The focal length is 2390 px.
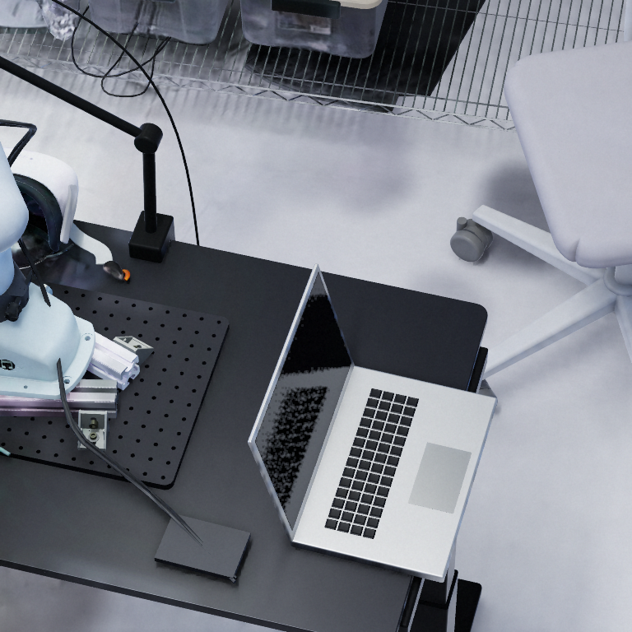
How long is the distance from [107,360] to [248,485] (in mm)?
268

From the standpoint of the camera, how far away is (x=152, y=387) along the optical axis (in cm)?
333.7

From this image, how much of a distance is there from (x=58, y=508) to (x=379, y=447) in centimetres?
44.4

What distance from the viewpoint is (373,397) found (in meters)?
3.323

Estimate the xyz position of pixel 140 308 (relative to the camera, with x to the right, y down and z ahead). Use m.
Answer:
(-0.251, -0.011, 3.426)

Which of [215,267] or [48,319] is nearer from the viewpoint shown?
[48,319]

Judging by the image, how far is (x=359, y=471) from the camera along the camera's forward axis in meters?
3.241

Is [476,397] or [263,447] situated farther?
[476,397]

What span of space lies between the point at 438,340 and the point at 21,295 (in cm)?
60.3

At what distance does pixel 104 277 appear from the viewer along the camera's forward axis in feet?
11.416

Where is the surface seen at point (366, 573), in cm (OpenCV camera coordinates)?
(6.7, 34.0, 315.7)

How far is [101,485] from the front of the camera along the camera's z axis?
127.75 inches

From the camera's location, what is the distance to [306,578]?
10.340ft

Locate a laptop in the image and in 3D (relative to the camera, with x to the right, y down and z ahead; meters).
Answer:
[416,439], at (0.138, 0.170, 3.278)

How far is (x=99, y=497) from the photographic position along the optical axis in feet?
10.607

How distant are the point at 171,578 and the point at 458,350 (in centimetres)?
55.0

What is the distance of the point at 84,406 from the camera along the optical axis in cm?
328.1
